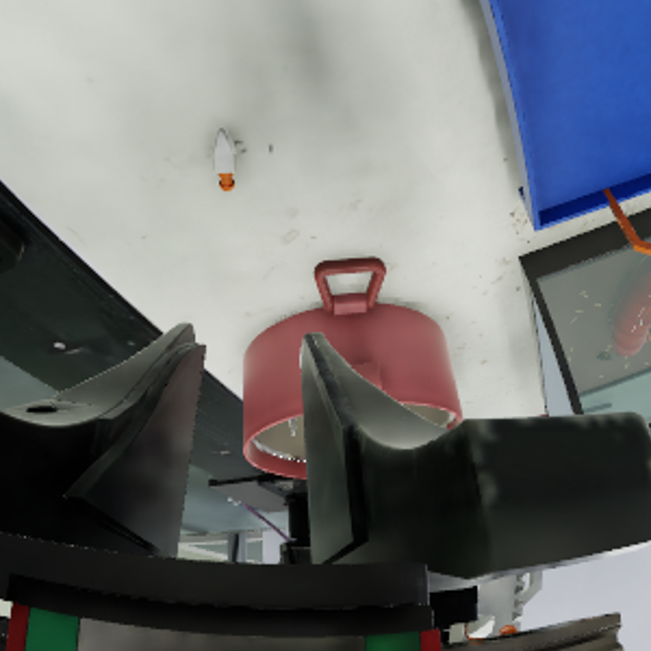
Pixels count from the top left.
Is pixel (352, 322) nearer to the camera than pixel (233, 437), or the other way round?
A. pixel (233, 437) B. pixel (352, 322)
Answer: B. pixel (352, 322)
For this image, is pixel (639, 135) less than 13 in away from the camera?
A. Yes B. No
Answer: A. Yes
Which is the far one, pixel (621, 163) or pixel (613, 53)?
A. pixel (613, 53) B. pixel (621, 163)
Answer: B. pixel (621, 163)
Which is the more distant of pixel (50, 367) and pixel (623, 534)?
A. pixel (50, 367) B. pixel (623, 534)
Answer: A. pixel (50, 367)
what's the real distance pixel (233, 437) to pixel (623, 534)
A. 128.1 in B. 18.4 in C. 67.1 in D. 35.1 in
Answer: B. 18.4 in
